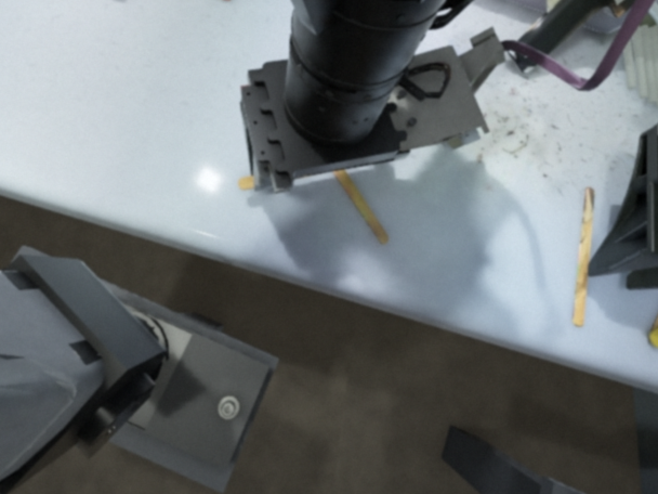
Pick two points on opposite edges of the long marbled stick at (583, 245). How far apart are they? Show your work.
Real span: about 13.4 cm
Endpoints: (577, 326), (589, 186)
Span in pixels = sqrt((589 - 577)^2 + (326 - 186)^2) = 141 px
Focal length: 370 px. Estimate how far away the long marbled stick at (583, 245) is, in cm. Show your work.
Distance from the camera = focal length * real span / span in pixels = 370 * 13.4 / 141 = 35.2 cm
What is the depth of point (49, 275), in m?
0.16
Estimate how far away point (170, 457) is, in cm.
26.9
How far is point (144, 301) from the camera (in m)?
0.29
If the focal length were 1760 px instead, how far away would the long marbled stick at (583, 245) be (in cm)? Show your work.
Distance from the camera = focal length * real span / span in pixels = 1760 * 13.4 / 141 = 167.3 cm
